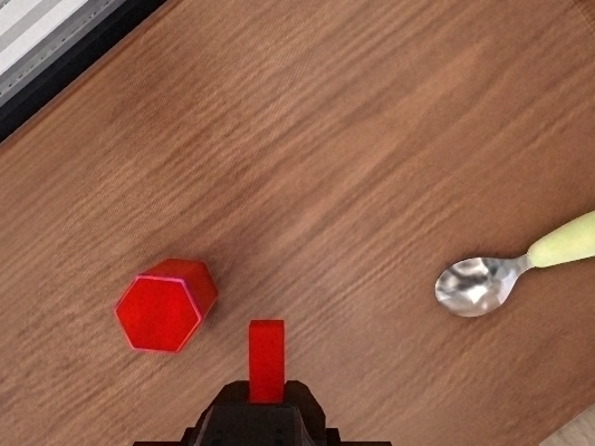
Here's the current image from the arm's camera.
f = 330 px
**Question:** What is the depth value of pixel (487, 327), in inches?
**Answer:** About 7.9 inches.

**Question:** Let me check the distance from pixel (487, 327) to the red hexagonal prism near (180, 288). Report lengths in inches.
**Answer:** Around 7.0 inches, point to point.

**Question:** Compare the red hexagonal prism near (180, 288) with pixel (40, 347): which one is closer to the camera?
**Answer:** The red hexagonal prism near (180, 288).

**Question:** Which has the larger distance to the camera, pixel (276, 339) or pixel (423, 12)?
**Answer:** Pixel (423, 12).

